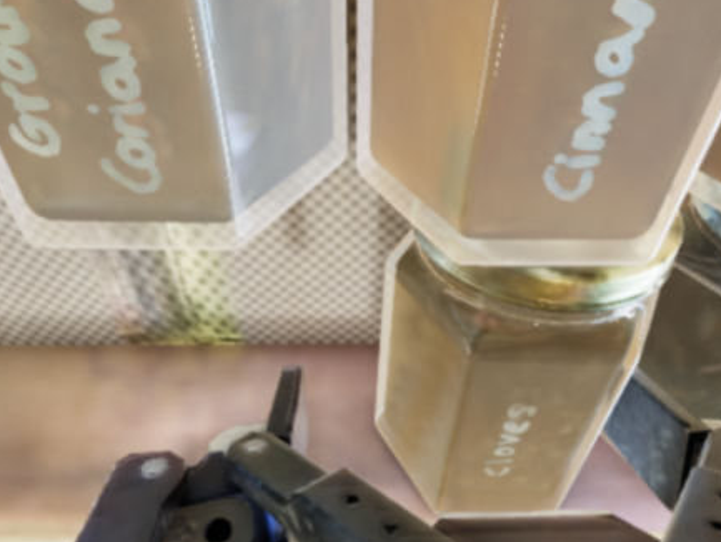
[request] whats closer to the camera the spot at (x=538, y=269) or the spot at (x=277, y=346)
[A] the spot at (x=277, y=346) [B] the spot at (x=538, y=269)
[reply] B
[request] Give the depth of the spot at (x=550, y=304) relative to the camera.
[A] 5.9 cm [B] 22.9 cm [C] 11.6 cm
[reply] C
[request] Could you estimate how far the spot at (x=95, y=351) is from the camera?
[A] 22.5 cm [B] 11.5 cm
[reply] A
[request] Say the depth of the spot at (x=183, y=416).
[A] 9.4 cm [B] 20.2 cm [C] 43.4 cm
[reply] B
